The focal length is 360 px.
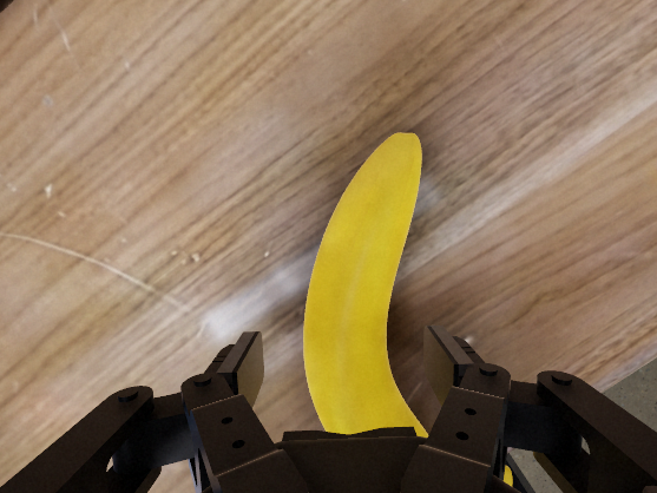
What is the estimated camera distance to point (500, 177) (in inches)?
6.55

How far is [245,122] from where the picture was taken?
16.6 cm

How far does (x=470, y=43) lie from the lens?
0.520 feet

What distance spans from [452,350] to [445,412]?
0.151 feet

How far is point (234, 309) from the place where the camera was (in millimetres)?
179

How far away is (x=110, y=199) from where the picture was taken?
17.3 cm

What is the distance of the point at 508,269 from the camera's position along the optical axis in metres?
0.17

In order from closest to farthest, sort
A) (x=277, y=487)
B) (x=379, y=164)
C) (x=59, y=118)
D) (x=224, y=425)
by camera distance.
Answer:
(x=277, y=487), (x=224, y=425), (x=379, y=164), (x=59, y=118)

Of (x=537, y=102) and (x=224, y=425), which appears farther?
(x=537, y=102)

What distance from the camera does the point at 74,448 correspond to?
0.268ft

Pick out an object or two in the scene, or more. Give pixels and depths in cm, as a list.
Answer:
- yellow toy banana (368,258): 14.0 cm

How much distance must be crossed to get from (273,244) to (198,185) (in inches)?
1.72

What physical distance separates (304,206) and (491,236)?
90 millimetres

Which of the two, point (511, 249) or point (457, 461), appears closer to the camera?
point (457, 461)

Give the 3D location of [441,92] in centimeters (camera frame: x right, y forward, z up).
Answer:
(5.1, 16.2, 7.0)

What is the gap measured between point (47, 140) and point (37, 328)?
0.09 metres

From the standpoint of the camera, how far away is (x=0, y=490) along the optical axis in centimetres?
7.1

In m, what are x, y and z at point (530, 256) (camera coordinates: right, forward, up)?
(0.097, 0.171, -0.005)
